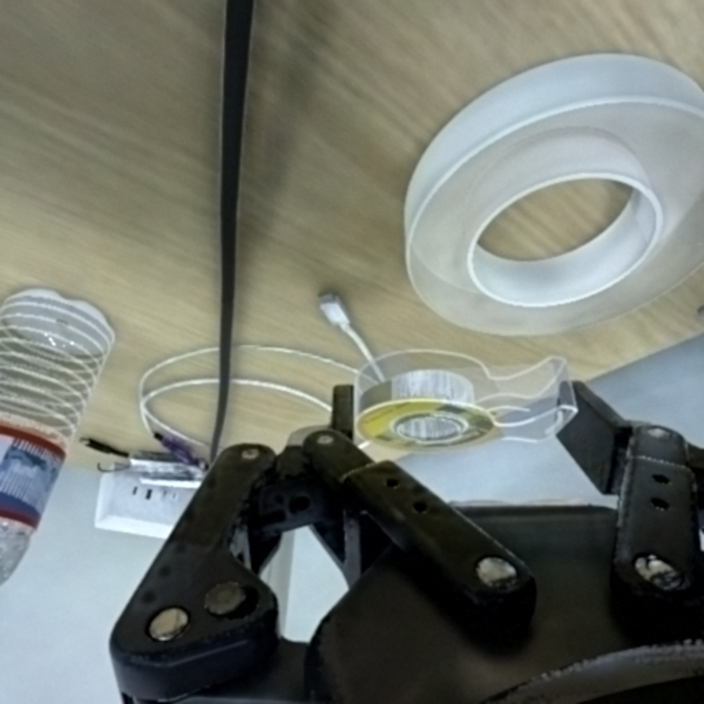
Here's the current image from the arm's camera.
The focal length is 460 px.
Can you tell if the black power cable at (x=237, y=50) is closer to the camera than the silver-grey block at (x=197, y=472)? Reply YES or NO. YES.
What is the true 3D distance from the silver-grey block at (x=197, y=472) to the streaked rectangular hub at (x=169, y=461)? Round it. Write numbers in words. Three centimetres.
Range to the tape dispenser at (x=414, y=385)? Round it. Write numbers in words. Sixteen centimetres.
distance from camera to pixel (x=213, y=624)? Round it. Write numbers in words. Seven centimetres.
